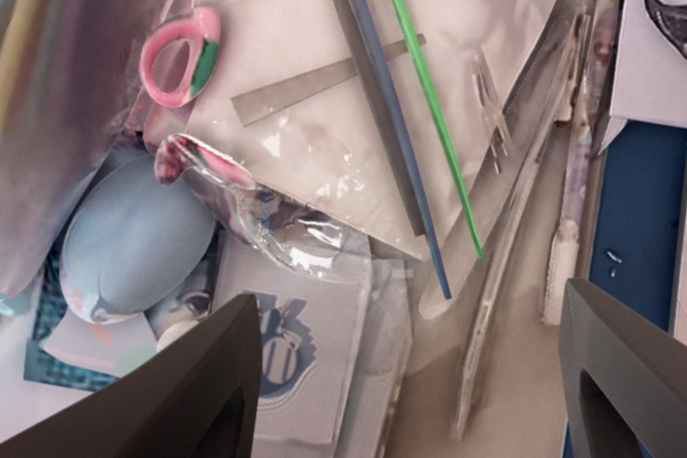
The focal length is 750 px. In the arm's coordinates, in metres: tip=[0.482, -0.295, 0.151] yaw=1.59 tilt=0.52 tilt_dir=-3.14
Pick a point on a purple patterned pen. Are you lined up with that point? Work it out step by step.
Purple patterned pen: at (575, 171)
Where the gripper would land: (403, 246)
Error right in the image: about 0.070 m
Error up in the image: about 0.028 m
Image right, in the arm's axes = (cos(yaw), sin(yaw)) = (cos(1.59), sin(1.59)) = (-0.019, 1.000)
Image up, in the arm's axes = (-sin(yaw), cos(yaw)) = (-1.000, -0.019)
Move = error right * image right + error up * image up = 0.070 * (-0.019, 1.000) + 0.028 * (-1.000, -0.019) = (-0.029, 0.069) m
Target = tip + move = (0.482, -0.295) + (-0.029, 0.069) = (0.453, -0.226) m
Distance to move = sqrt((-0.029)^2 + 0.069^2) = 0.075 m
Lined up (within 0.02 m)? 0.075 >= 0.02, so no
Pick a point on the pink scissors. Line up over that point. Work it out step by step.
Pink scissors: at (202, 58)
Where the gripper would land: (403, 246)
Error right in the image: about -0.066 m
Error up in the image: about 0.063 m
Image right, in the arm's axes = (cos(yaw), sin(yaw)) = (cos(1.59), sin(1.59)) = (-0.019, 1.000)
Image up, in the arm's axes = (-sin(yaw), cos(yaw)) = (-1.000, -0.019)
Move = error right * image right + error up * image up = -0.066 * (-0.019, 1.000) + 0.063 * (-1.000, -0.019) = (-0.062, -0.067) m
Target = tip + move = (0.482, -0.295) + (-0.062, -0.067) = (0.420, -0.362) m
Distance to move = sqrt((-0.062)^2 + (-0.067)^2) = 0.091 m
Lined up to begin with (within 0.02 m)? 0.091 >= 0.02, so no
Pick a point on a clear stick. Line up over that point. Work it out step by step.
Clear stick: at (554, 104)
Where the gripper would land: (403, 246)
Error right in the image: about 0.061 m
Error up in the image: about 0.055 m
Image right, in the arm's axes = (cos(yaw), sin(yaw)) = (cos(1.59), sin(1.59)) = (-0.019, 1.000)
Image up, in the arm's axes = (-sin(yaw), cos(yaw)) = (-1.000, -0.019)
Move = error right * image right + error up * image up = 0.061 * (-0.019, 1.000) + 0.055 * (-1.000, -0.019) = (-0.056, 0.060) m
Target = tip + move = (0.482, -0.295) + (-0.056, 0.060) = (0.426, -0.235) m
Distance to move = sqrt((-0.056)^2 + 0.060^2) = 0.082 m
Lined up to begin with (within 0.02 m)? 0.082 >= 0.02, so no
